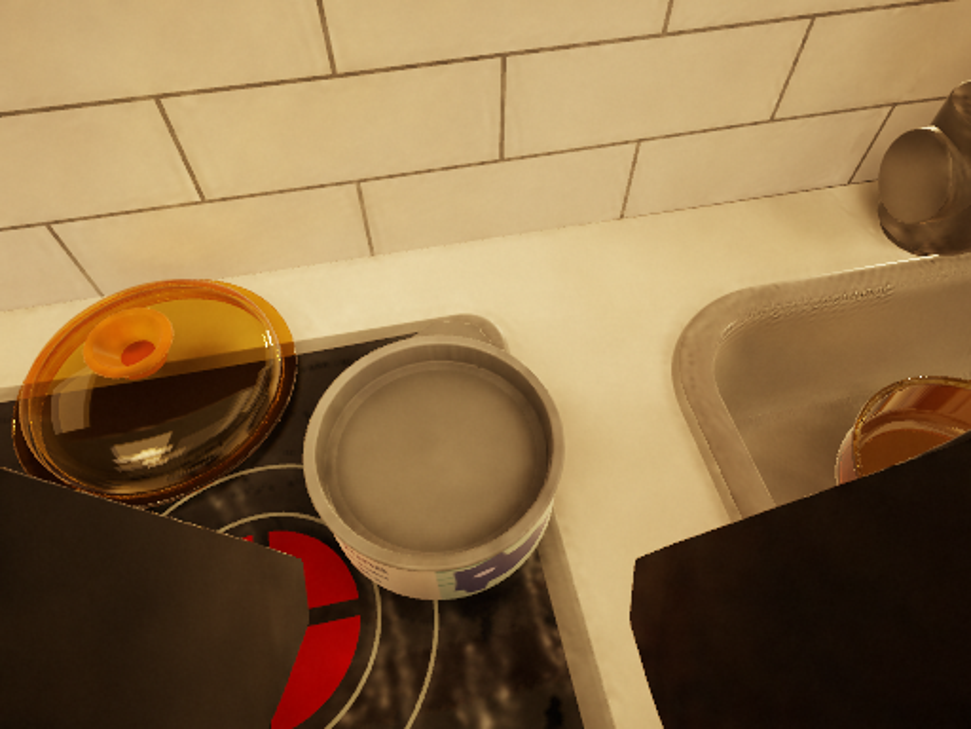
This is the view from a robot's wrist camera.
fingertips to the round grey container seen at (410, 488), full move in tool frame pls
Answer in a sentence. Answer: The gripper should go 17 millimeters to the left, 20 millimeters down and 62 millimeters forward.
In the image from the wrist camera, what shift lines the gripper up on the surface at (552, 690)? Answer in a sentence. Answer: The offset is 19 millimeters to the right and 62 millimeters down.
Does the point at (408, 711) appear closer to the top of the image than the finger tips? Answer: Nope.
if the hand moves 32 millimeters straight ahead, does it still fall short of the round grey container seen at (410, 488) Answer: Yep.
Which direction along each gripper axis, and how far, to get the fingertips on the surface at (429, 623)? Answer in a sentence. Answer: The gripper should go 12 millimeters to the left, 53 millimeters down and 51 millimeters forward.
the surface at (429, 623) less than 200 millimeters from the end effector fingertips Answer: Yep.
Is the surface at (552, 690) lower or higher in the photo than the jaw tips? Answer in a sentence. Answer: In the photo, the surface at (552, 690) appears lower than the jaw tips.
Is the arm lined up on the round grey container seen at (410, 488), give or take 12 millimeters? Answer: Nope.
